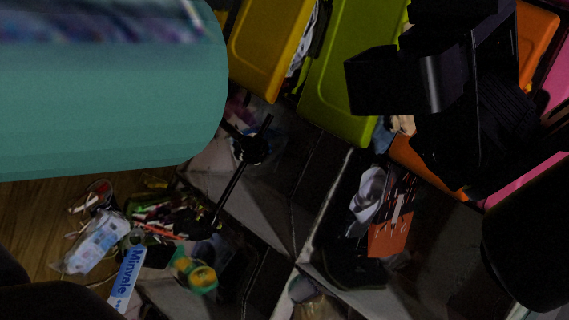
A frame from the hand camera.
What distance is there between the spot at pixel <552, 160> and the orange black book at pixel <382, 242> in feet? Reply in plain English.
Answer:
Looks like 1.5 feet.
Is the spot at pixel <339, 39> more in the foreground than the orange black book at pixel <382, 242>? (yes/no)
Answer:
Yes
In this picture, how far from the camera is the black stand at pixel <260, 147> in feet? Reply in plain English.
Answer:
Maybe 4.9 feet.
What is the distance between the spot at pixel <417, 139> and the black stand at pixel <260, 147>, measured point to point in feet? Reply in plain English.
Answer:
Straight line: 3.4 feet.
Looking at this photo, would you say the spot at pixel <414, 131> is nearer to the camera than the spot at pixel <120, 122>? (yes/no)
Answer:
No
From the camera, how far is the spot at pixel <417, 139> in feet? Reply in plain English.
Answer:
1.5 feet from the camera.
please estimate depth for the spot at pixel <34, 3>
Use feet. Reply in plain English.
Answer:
I'd say 0.5 feet.
